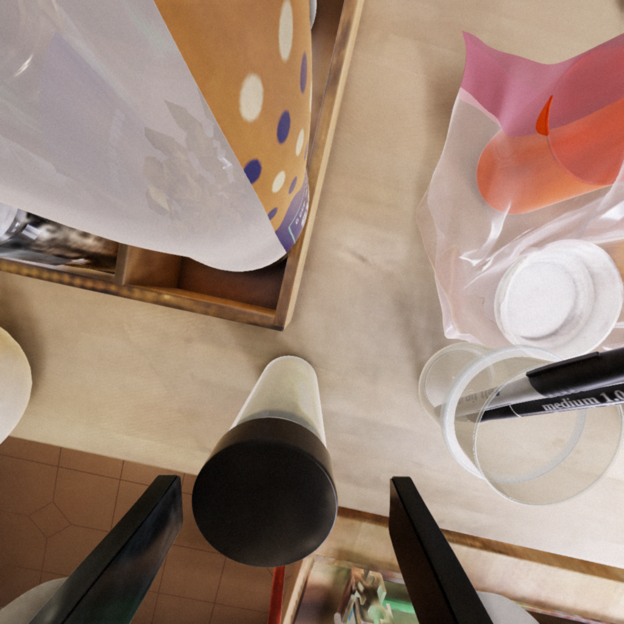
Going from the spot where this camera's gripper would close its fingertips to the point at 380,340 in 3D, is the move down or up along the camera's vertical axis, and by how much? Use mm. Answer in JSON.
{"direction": "up", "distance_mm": 42}

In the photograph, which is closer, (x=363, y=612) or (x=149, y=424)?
(x=149, y=424)

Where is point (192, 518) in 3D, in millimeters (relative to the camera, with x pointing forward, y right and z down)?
(1173, -728, 1258)

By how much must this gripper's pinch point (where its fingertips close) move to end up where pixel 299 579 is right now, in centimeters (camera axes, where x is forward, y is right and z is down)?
(17.0, -0.7, 28.0)

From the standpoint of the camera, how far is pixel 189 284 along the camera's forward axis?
15.6cm

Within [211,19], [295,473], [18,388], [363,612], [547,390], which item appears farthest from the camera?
[363,612]

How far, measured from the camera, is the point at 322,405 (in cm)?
17.6

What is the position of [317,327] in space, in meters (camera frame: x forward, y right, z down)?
(0.170, 0.005, 0.014)

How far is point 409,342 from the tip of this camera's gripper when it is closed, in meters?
0.139

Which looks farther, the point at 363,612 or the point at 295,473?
the point at 363,612

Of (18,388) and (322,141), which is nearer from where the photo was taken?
(322,141)

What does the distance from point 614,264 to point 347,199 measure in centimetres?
21.2

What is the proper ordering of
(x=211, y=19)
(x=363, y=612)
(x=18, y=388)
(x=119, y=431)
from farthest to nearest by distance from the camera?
1. (x=363, y=612)
2. (x=119, y=431)
3. (x=18, y=388)
4. (x=211, y=19)

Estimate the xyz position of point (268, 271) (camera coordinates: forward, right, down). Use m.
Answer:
(0.156, -0.035, -0.033)

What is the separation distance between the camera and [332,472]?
72 millimetres

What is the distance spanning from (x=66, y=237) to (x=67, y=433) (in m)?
0.191

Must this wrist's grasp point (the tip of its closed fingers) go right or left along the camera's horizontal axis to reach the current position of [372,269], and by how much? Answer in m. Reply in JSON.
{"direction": "right", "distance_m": 0.061}

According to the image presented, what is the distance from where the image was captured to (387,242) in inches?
6.46

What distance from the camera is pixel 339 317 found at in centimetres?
16.9

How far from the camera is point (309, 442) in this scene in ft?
0.236

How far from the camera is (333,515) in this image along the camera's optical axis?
0.069 meters

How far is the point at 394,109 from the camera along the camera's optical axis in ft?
0.507

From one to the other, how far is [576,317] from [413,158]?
19.5 cm

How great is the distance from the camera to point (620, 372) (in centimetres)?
7.8

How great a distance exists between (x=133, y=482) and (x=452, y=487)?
174.3 centimetres

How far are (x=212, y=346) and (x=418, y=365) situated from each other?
0.185 metres

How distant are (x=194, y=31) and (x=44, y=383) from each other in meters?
0.283
